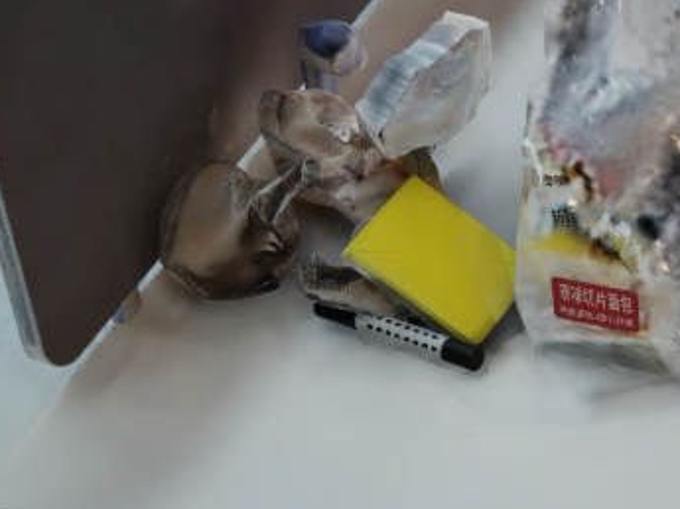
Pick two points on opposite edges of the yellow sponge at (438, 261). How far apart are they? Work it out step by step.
Real size ≈ 10.5 cm
Opposite edges: (376, 215), (504, 311)
Apparent size = √((504 - 376)² + (311 - 215)²) = 160 px
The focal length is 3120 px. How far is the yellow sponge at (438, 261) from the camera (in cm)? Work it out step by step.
Distance from the camera = focal length × real size / apparent size = 3120 × 10.5 / 160 = 204.8 cm
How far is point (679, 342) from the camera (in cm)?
197.2
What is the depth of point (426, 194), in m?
2.05
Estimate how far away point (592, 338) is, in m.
2.00
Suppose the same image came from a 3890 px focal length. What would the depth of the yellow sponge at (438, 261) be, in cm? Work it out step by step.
Distance from the camera = focal length × real size / apparent size = 3890 × 10.5 / 160 = 255.3 cm
